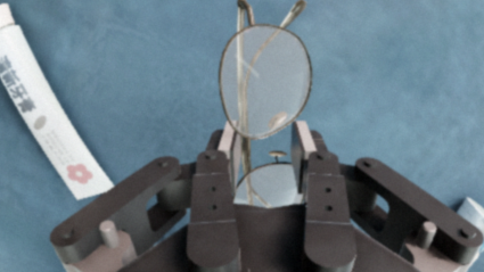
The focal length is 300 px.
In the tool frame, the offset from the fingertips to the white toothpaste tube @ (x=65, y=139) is 160 mm to the left, 21 mm down and 47 mm forward.
